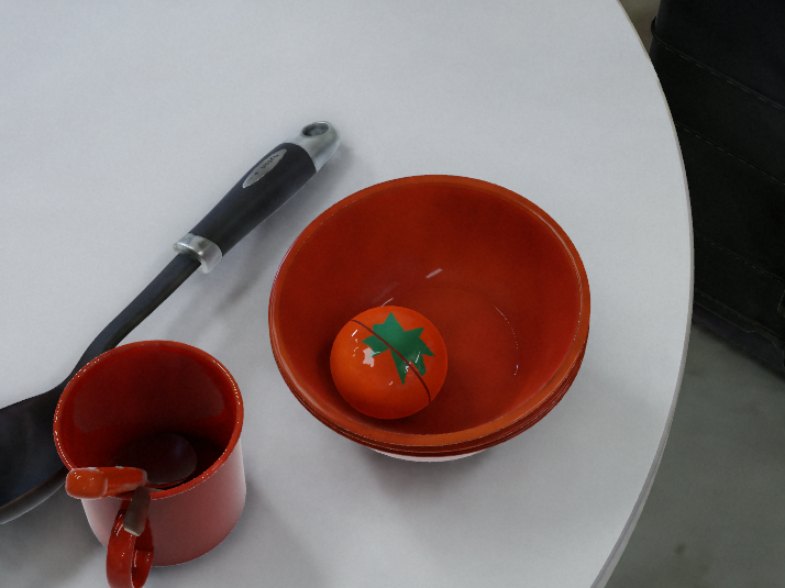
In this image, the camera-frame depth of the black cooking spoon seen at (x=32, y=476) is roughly 0.88 metres.
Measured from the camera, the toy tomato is 0.87 metres away.
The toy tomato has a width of 0.06 metres.
